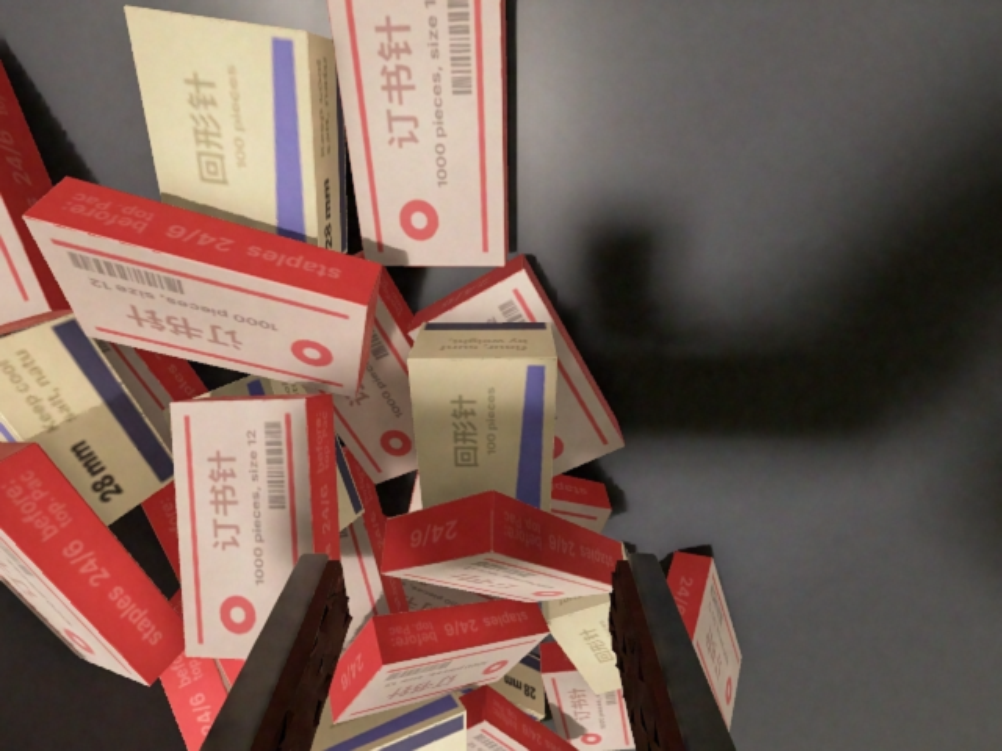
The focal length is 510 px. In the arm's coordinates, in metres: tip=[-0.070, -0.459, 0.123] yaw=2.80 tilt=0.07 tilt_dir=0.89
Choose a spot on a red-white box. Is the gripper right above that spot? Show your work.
Red-white box: pixel (393, 676)
Going straight down, the gripper lands at: (488, 456)
Error right in the image ≈ -0.029 m
Error up in the image ≈ -0.071 m
Image right, in the arm's axes = (cos(yaw), sin(yaw)) = (cos(2.80), sin(2.80)) = (-0.942, 0.335)
Image up, in the arm's axes = (-sin(yaw), cos(yaw)) = (-0.335, -0.942)
Move = error right * image right + error up * image up = -0.029 * (-0.942, 0.335) + (-0.071) * (-0.335, -0.942) = (0.051, 0.057) m
Goal = tip + move = (-0.070, -0.459) + (0.051, 0.057) = (-0.019, -0.402) m
Distance to move = sqrt(0.051^2 + 0.057^2) = 0.076 m
Lined up (within 0.02 m)? 0.076 >= 0.02, so no
